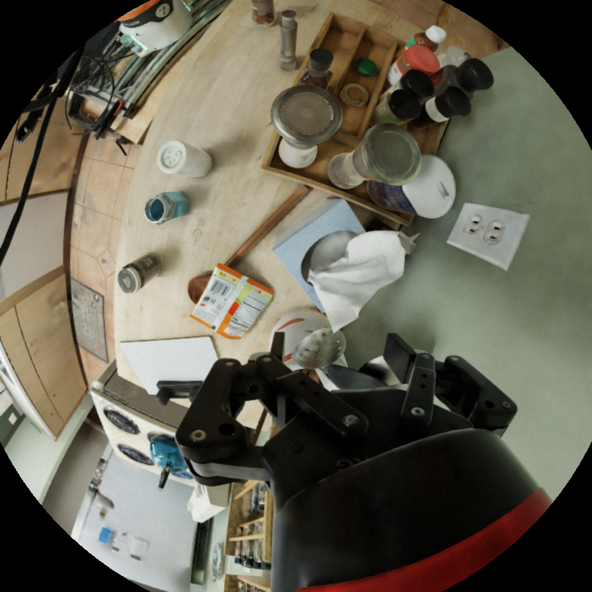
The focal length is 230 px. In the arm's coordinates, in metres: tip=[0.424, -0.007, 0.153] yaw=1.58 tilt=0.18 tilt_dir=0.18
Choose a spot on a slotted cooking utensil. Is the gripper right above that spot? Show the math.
Slotted cooking utensil: pixel (326, 348)
Going straight down, the gripper lands at: (319, 290)
Gap right in the picture ≈ 0.005 m
Gap up in the picture ≈ -0.040 m
Picture right, in the arm's axes = (cos(yaw), sin(yaw)) = (cos(1.58), sin(1.58)) = (-0.009, 1.000)
Picture up, in the arm's axes = (-sin(yaw), cos(yaw)) = (-1.000, -0.009)
Move = gap right * picture right + gap up * picture up = 0.005 * (-0.009, 1.000) + (-0.040) * (-1.000, -0.009) = (0.040, 0.005) m
Goal = tip + move = (0.424, -0.007) + (0.040, 0.005) = (0.464, -0.002) m
Length of the move = sqrt(0.040^2 + 0.005^2) = 0.040 m
Lined up (within 0.02 m)? 0.040 >= 0.02, so no
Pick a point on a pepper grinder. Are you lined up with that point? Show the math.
Pepper grinder: pixel (340, 171)
Going straight down, the gripper lands at: (319, 290)
Gap right in the picture ≈ 0.038 m
Gap up in the picture ≈ 0.144 m
Picture right, in the arm's axes = (cos(yaw), sin(yaw)) = (cos(1.58), sin(1.58)) = (-0.009, 1.000)
Picture up, in the arm's axes = (-sin(yaw), cos(yaw)) = (-1.000, -0.009)
Move = gap right * picture right + gap up * picture up = 0.038 * (-0.009, 1.000) + 0.144 * (-1.000, -0.009) = (-0.144, 0.037) m
Goal = tip + move = (0.424, -0.007) + (-0.144, 0.037) = (0.280, 0.030) m
Length of the move = sqrt((-0.144)^2 + 0.037^2) = 0.149 m
Lined up (within 0.02 m)? 0.149 >= 0.02, so no
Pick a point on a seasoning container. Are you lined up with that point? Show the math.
Seasoning container: pixel (438, 111)
Going straight down, the gripper lands at: (319, 290)
Gap right in the picture ≈ 0.182 m
Gap up in the picture ≈ 0.271 m
Picture right, in the arm's axes = (cos(yaw), sin(yaw)) = (cos(1.58), sin(1.58)) = (-0.009, 1.000)
Picture up, in the arm's axes = (-sin(yaw), cos(yaw)) = (-1.000, -0.009)
Move = gap right * picture right + gap up * picture up = 0.182 * (-0.009, 1.000) + 0.271 * (-1.000, -0.009) = (-0.273, 0.180) m
Goal = tip + move = (0.424, -0.007) + (-0.273, 0.180) = (0.151, 0.173) m
Length of the move = sqrt((-0.273)^2 + 0.180^2) = 0.327 m
Lined up (within 0.02 m)? 0.327 >= 0.02, so no
